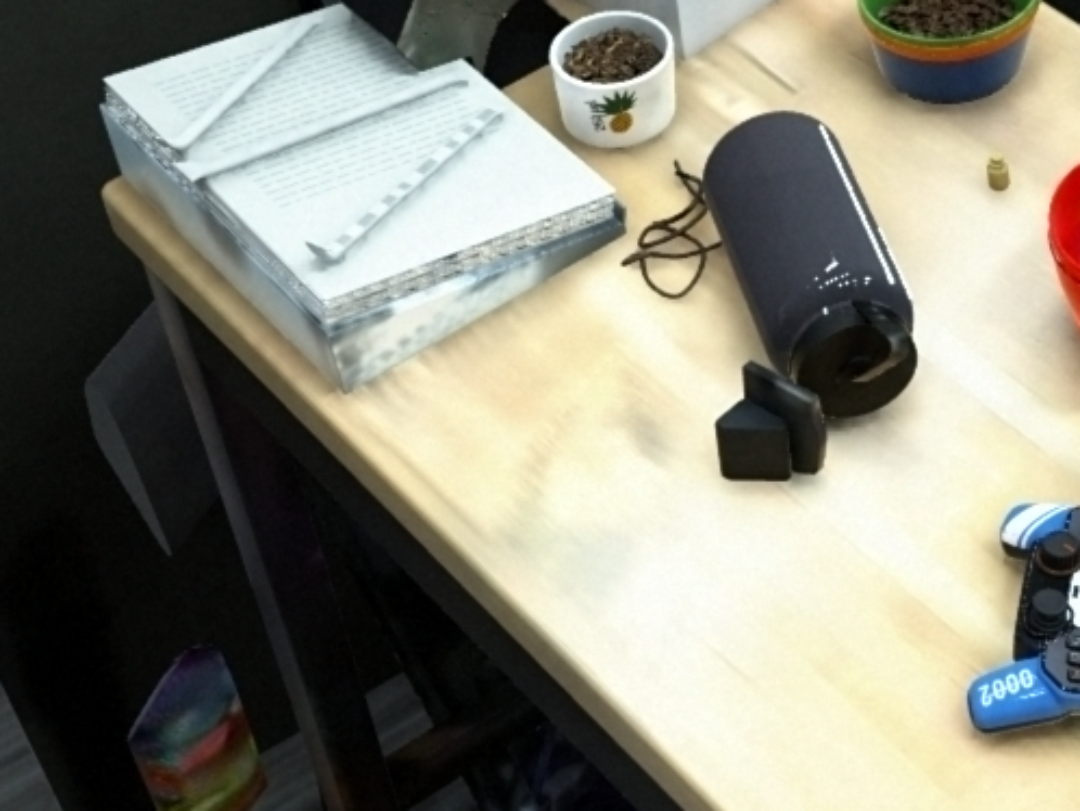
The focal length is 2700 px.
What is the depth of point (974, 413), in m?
1.598
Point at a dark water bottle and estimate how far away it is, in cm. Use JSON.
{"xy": [792, 198], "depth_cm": 160.6}
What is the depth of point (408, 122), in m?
1.762
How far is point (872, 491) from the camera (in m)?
1.565
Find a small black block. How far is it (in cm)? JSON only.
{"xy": [766, 441], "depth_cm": 155.3}
